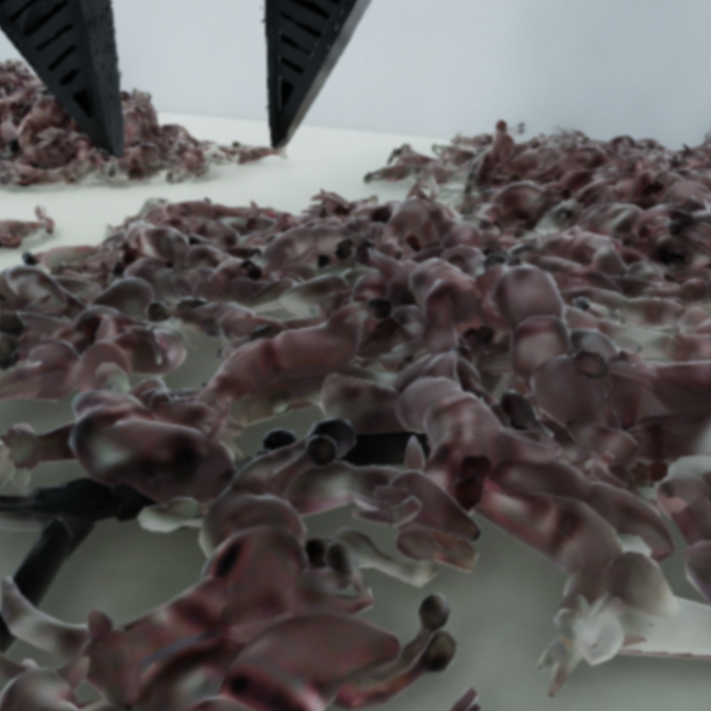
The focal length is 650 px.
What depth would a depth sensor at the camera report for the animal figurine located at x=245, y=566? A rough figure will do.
8 cm.

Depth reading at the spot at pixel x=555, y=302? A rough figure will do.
14 cm.

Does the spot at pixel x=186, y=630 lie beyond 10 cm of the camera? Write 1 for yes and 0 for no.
0

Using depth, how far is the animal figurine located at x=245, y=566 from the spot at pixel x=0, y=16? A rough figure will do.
10 cm.

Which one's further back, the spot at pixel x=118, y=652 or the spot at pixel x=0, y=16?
The spot at pixel x=0, y=16.

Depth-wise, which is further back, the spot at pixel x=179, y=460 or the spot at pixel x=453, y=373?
The spot at pixel x=453, y=373.

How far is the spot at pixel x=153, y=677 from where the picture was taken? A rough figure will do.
7 cm.

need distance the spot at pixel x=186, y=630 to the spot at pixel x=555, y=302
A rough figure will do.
10 cm.

